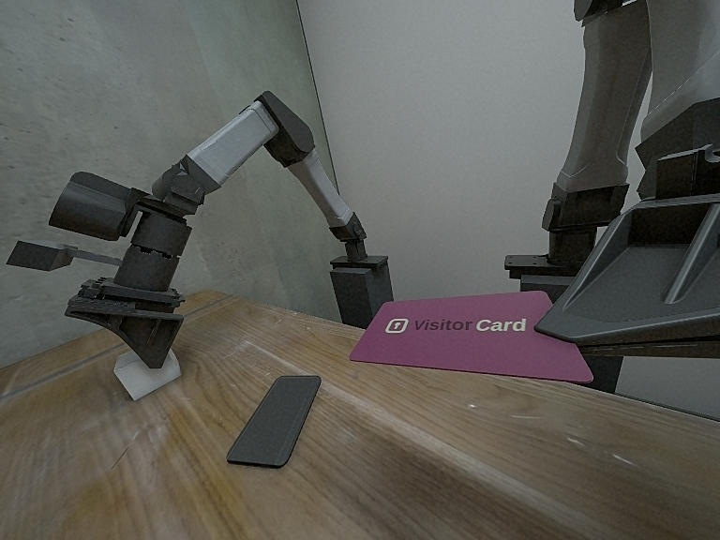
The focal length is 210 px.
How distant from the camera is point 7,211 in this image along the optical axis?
481 mm

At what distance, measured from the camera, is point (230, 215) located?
84.1cm

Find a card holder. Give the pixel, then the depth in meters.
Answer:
(292, 401), 0.234 meters

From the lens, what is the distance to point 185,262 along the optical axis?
734mm

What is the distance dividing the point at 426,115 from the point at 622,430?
1088 mm

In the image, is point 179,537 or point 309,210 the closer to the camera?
point 179,537

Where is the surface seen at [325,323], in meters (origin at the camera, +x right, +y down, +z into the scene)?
(-0.063, 0.099, 0.389)

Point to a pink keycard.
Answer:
(505, 340)

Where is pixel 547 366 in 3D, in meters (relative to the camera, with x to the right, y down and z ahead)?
(0.060, 0.030, 0.067)

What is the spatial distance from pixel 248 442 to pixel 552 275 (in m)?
0.528

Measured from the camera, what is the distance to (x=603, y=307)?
7.6 centimetres

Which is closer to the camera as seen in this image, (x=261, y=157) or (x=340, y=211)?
(x=340, y=211)

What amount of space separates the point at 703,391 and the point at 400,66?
167.0 cm

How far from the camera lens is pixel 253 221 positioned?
91.3cm

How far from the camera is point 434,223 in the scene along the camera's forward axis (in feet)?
3.480

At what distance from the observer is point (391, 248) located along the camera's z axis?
125.7 cm

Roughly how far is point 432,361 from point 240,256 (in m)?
0.952

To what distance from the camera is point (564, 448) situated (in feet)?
0.518

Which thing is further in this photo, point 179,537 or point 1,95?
point 1,95
